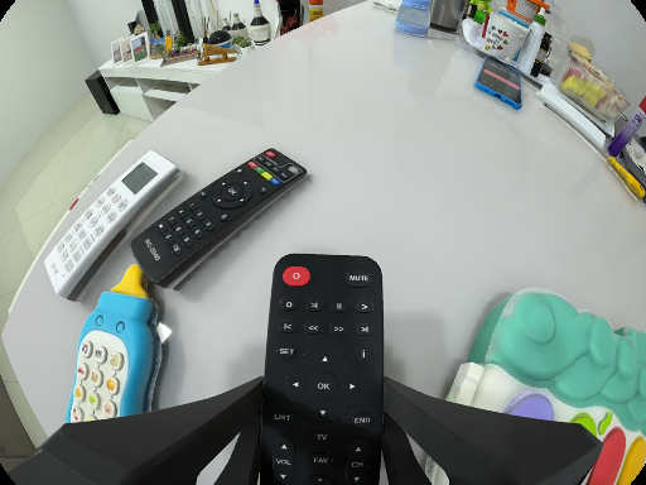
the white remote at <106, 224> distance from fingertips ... 8.1 inches.
